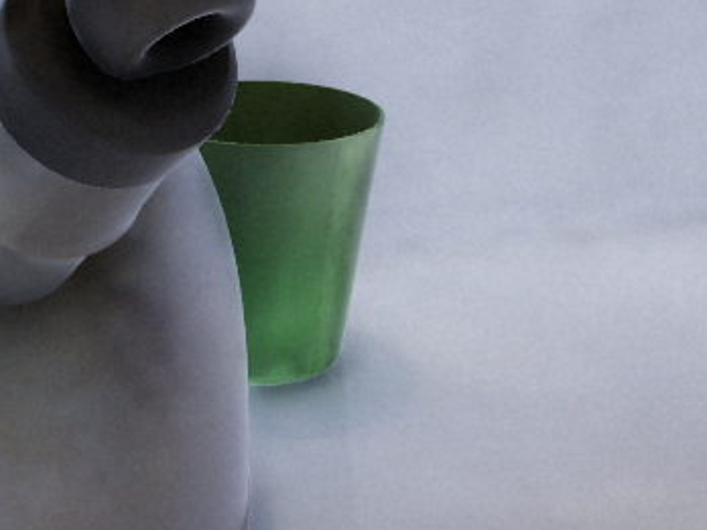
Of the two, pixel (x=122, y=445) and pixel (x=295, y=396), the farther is pixel (x=295, y=396).
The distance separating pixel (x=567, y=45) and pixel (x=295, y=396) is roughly 8.1 inches.
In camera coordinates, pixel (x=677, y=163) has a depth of 21.0 inches.
